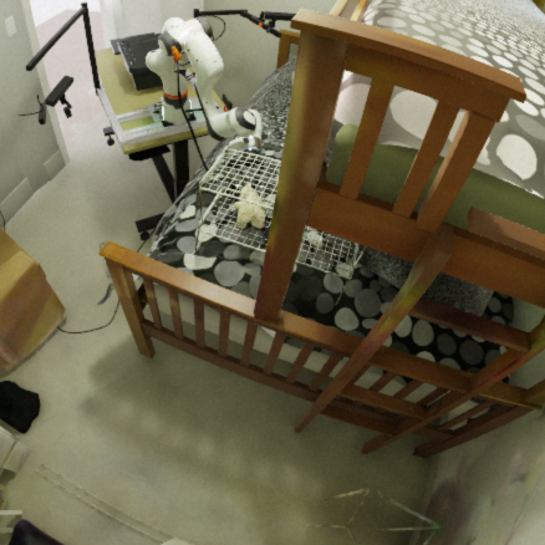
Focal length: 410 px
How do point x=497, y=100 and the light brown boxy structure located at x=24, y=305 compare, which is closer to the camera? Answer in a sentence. Point x=497, y=100 is closer to the camera.
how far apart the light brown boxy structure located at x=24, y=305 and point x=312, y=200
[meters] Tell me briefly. 1.54 meters or so.
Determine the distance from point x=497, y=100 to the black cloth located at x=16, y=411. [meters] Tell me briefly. Roughly 2.22 meters in a straight line.
